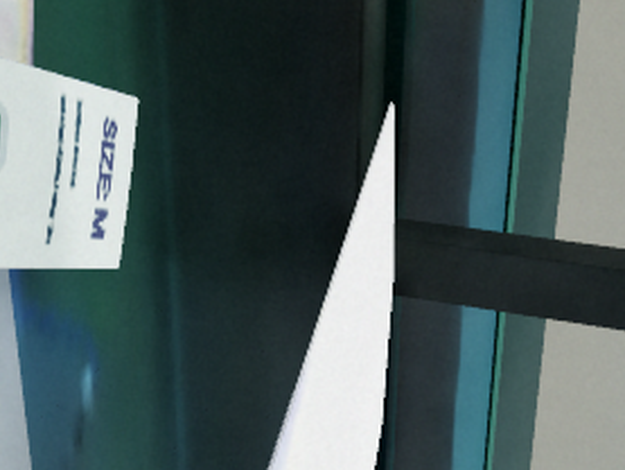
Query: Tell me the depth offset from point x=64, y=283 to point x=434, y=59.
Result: 433 millimetres.
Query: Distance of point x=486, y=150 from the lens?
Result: Maybe 1118 millimetres.
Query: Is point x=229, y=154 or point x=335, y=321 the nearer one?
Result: Point x=335, y=321, I think.
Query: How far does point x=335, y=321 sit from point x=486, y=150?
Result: Close to 972 millimetres.
